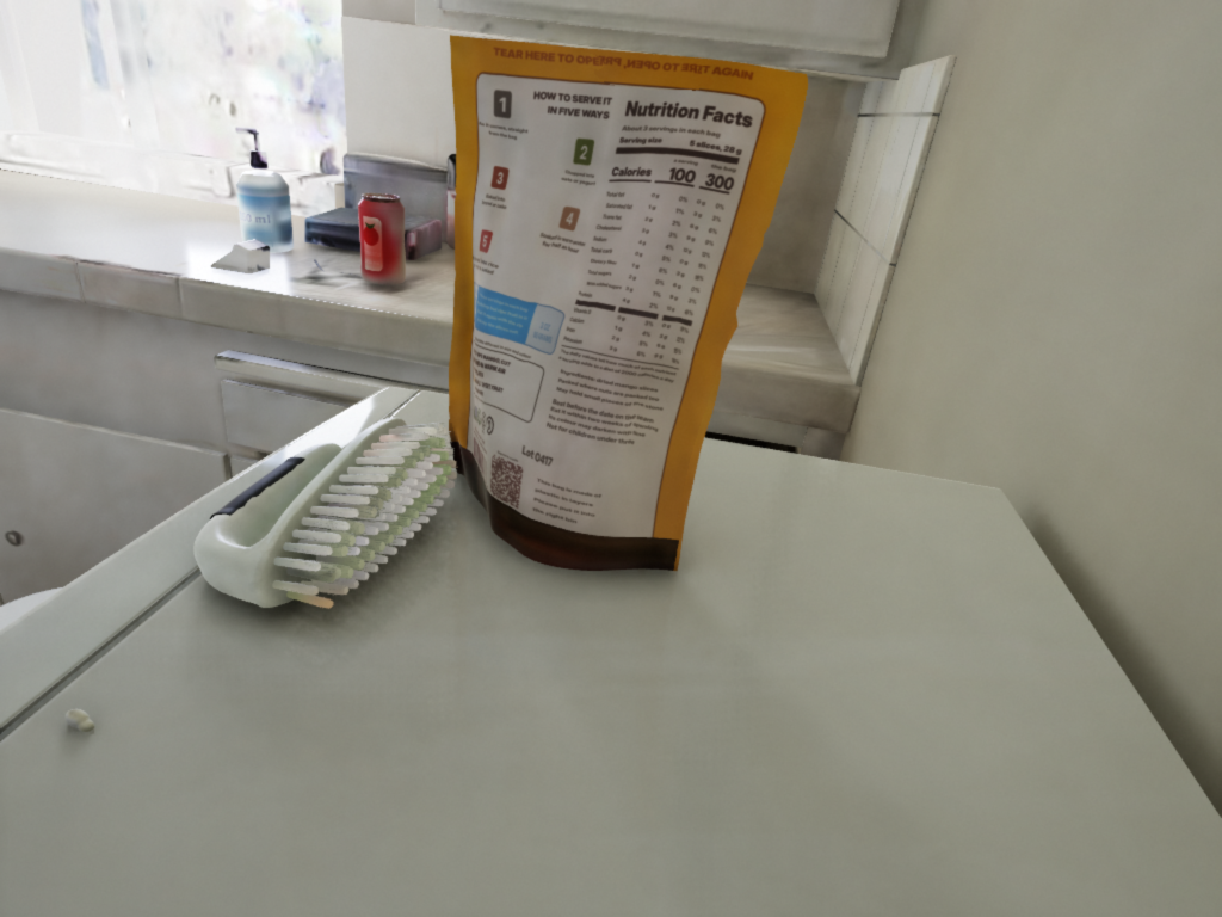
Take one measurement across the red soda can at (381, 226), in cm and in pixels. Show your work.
Real span: about 13.3 cm
Opposite edges: (380, 193), (383, 283)
Span in pixels = sqrt((383 - 380)^2 + (283 - 193)^2) = 90 px
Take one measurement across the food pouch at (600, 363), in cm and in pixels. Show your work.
Real span: about 19.8 cm
Opposite edges: (582, 570), (629, 51)
Span in pixels = sqrt((629 - 582)^2 + (570 - 51)^2) = 521 px
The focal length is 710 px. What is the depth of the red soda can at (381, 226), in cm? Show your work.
Distance from the camera = focal length * real span / span in pixels = 710 * 13.3 / 90 = 104.9 cm
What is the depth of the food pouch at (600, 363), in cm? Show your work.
Distance from the camera = focal length * real span / span in pixels = 710 * 19.8 / 521 = 27.0 cm
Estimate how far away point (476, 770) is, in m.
0.203
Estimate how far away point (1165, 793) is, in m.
0.222
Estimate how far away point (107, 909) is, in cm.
16.1
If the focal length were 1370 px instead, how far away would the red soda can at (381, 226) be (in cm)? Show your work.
Distance from the camera = focal length * real span / span in pixels = 1370 * 13.3 / 90 = 202.5 cm
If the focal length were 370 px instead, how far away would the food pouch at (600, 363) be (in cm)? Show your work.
Distance from the camera = focal length * real span / span in pixels = 370 * 19.8 / 521 = 14.1 cm
